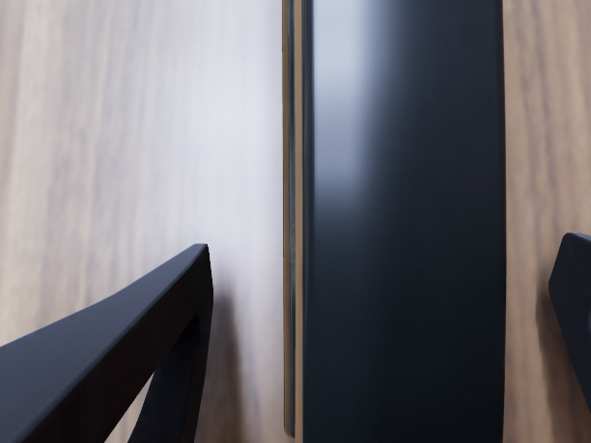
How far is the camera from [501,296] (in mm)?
77

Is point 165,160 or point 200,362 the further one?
point 165,160

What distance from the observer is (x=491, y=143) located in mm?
76

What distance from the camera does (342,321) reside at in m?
0.078

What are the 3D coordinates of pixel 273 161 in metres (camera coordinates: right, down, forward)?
(-0.005, -0.014, 0.125)

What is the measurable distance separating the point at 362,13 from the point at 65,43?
8.7 centimetres

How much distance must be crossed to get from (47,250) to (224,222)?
0.041m

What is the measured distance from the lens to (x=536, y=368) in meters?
0.117

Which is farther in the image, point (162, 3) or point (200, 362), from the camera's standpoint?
point (162, 3)

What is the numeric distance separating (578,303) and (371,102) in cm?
5.6

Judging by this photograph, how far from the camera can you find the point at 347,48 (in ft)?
0.246

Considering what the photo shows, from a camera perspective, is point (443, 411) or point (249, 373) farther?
point (249, 373)

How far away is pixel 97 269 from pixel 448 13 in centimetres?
9.2

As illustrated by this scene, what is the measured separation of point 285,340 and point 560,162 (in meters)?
0.077

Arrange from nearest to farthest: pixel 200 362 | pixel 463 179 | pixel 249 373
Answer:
pixel 463 179 → pixel 200 362 → pixel 249 373

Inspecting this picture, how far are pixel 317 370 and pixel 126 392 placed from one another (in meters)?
0.029

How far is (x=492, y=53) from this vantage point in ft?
0.246

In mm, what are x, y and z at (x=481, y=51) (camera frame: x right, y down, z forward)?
(27, -24, 75)

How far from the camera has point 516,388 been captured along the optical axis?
117 millimetres

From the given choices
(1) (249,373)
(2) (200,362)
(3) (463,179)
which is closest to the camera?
(3) (463,179)

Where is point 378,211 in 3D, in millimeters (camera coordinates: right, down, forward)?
(12, -1, 76)

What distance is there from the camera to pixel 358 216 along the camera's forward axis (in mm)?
76

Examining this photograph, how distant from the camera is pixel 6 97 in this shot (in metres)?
0.128
